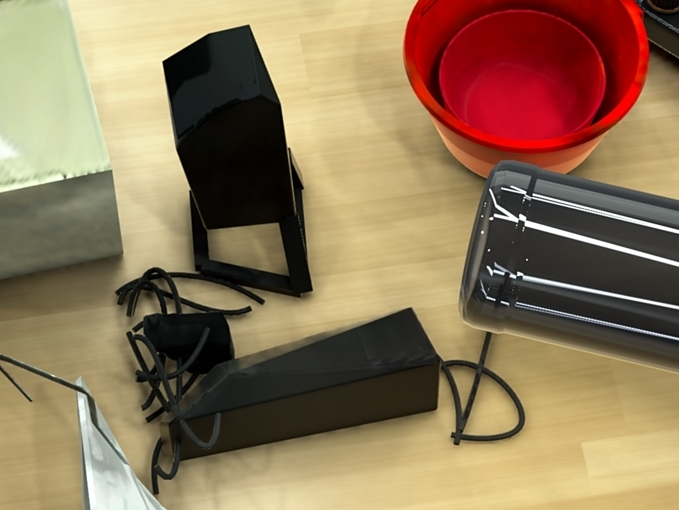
Between point (676, 157) and the black speaker at (342, 396), what's the distance in centimetres? Use a full sentence.
=> Measured point to point, point (676, 157) and the black speaker at (342, 396) are 28 centimeters apart.
Estimate the camera's range to the dark container at (559, 226). Use centimetres. Use a full sentence.
=> From the lens, the dark container at (559, 226) is about 128 centimeters away.
How far does the camera sit from the black speaker at (342, 396) in centimetres? Use a full sentence.
=> Looking through the camera, the black speaker at (342, 396) is about 129 centimeters away.
